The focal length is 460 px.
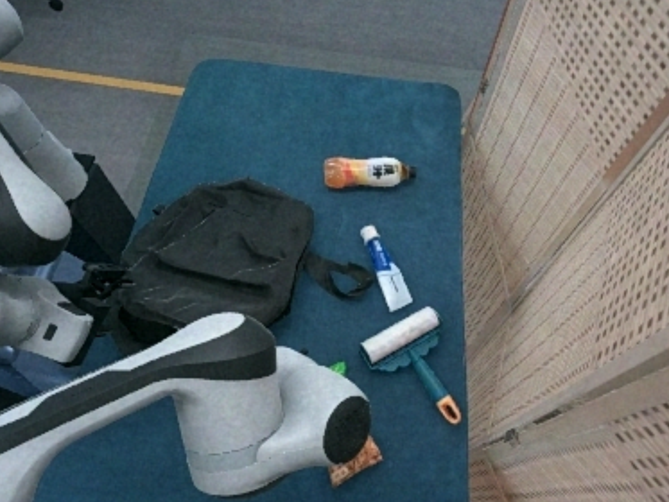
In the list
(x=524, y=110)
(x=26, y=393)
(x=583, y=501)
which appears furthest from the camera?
(x=26, y=393)

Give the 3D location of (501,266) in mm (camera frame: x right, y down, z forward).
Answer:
(468, 46, 1222)

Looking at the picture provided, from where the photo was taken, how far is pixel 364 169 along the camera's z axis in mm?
1063

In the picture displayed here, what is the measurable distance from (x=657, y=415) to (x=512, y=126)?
783mm

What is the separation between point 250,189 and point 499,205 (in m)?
0.622

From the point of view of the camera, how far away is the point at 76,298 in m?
0.693

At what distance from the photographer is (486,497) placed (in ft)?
3.128

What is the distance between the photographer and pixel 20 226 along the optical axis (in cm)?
52.8

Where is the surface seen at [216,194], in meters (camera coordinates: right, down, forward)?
(-0.246, -0.117, 1.074)

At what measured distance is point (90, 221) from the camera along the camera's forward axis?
114.6cm

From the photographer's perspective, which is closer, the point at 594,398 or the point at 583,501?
the point at 594,398

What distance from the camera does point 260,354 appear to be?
17.04 inches

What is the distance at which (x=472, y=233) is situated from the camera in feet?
4.502

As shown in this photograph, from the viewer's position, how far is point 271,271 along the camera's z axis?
2.960 feet

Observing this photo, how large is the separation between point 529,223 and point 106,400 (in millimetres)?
930

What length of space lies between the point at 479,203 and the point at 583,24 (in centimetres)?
57.9
